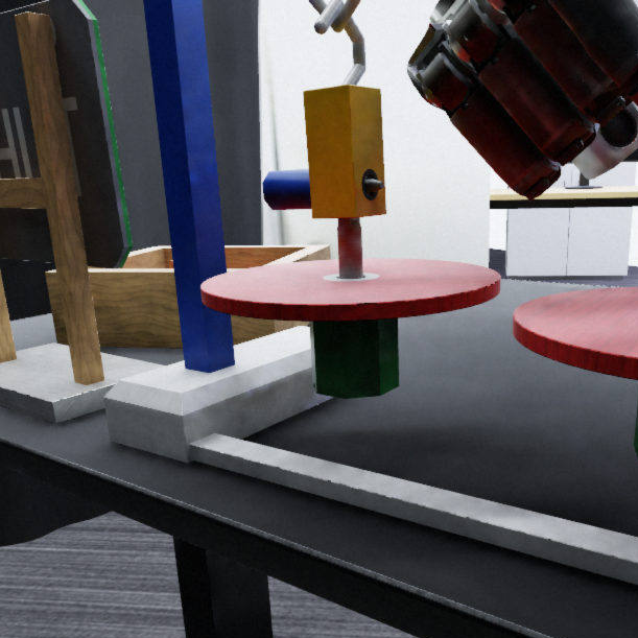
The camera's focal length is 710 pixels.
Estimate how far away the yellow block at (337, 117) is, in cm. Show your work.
True span: about 3.1 cm
Edges: (305, 120), (382, 115)
Apparent span = sqrt((382 - 305)^2 + (120 - 115)^2) = 77 px
Distance = focal length * true span / apparent span = 710 * 3.1 / 77 = 28.6 cm
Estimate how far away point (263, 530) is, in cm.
26.5
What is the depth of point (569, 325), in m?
0.22
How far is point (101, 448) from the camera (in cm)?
34.9
